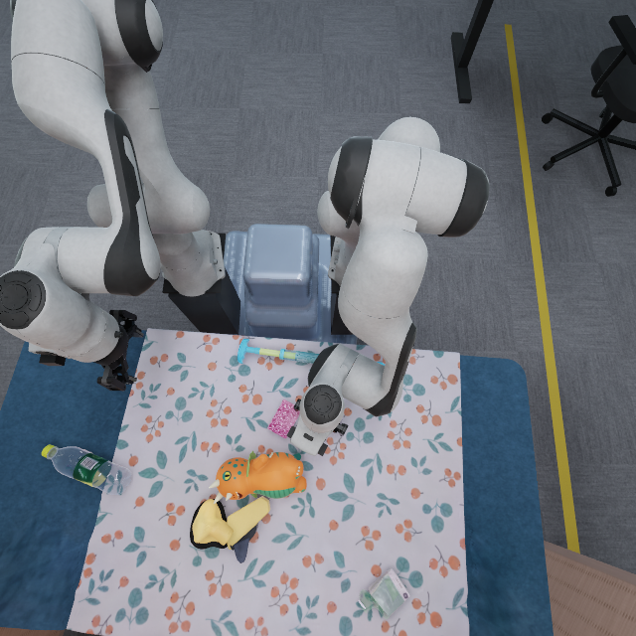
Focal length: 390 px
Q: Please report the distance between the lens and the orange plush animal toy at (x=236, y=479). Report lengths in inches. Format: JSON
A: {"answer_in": 34.9}
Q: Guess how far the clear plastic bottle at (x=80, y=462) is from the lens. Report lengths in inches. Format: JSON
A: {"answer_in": 36.5}
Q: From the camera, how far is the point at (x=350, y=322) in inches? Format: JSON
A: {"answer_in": 23.2}
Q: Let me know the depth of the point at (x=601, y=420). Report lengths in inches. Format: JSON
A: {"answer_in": 69.6}
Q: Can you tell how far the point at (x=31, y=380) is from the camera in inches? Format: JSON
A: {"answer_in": 41.6}
